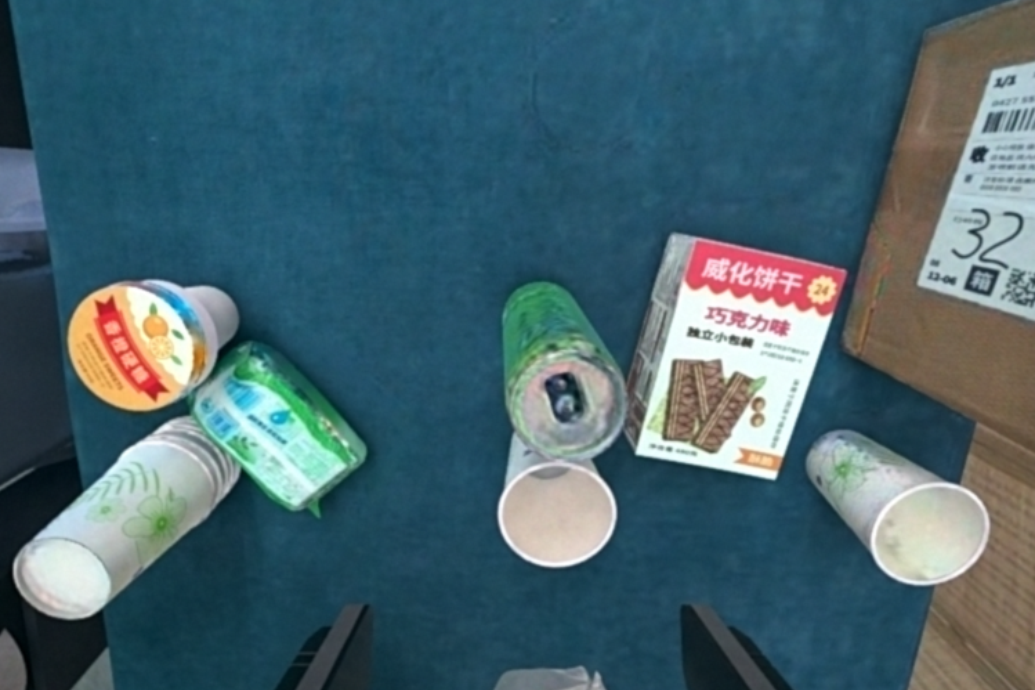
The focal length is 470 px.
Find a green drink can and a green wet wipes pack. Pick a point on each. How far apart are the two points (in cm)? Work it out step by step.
Green drink can: at (546, 340), depth ≈ 21.7 cm
Green wet wipes pack: at (241, 389), depth ≈ 32.9 cm
Offset across the image ≈ 20.8 cm
Depth offset = 32.9 − 21.7 = 11.2 cm
Total distance = √(offset across the image² + depth offset²) = √(20.8² + 11.2²) = 23.6 cm
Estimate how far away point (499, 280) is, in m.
0.346
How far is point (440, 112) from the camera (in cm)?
32.4
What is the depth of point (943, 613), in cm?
110.2
